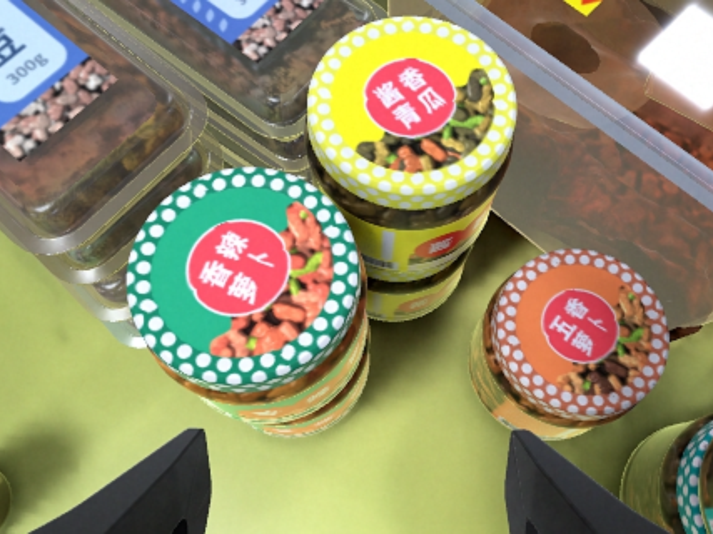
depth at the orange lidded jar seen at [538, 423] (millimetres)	393
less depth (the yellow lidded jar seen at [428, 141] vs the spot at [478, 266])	yellow lidded jar seen at [428, 141]
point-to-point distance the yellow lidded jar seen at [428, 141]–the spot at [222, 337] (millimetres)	124
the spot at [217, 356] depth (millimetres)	265
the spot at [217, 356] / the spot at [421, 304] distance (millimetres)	203
